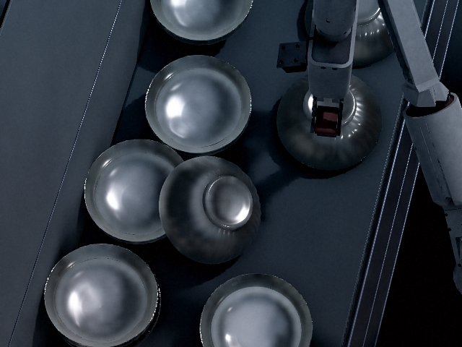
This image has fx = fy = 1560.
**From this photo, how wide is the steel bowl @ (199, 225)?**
0.4 feet

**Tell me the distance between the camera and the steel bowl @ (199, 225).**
5.3 feet

